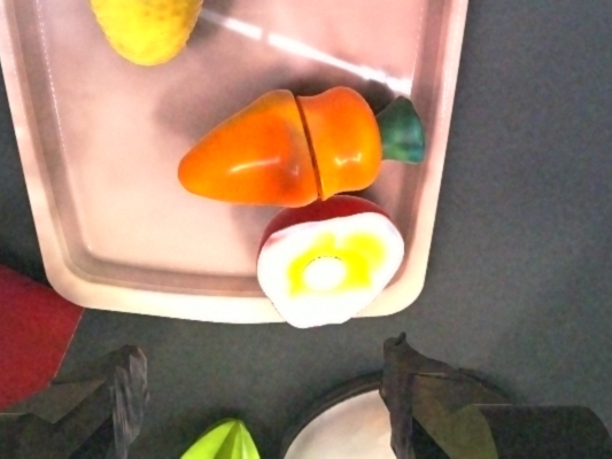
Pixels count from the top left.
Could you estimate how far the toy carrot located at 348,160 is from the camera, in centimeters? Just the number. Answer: 21.8
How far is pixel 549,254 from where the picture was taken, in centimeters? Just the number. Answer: 28.1
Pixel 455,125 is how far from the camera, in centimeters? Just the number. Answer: 25.2
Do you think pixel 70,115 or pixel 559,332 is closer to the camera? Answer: pixel 70,115
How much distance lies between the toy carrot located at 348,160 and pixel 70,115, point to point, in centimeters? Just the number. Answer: 10.3
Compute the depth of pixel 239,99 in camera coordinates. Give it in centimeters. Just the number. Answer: 24.4
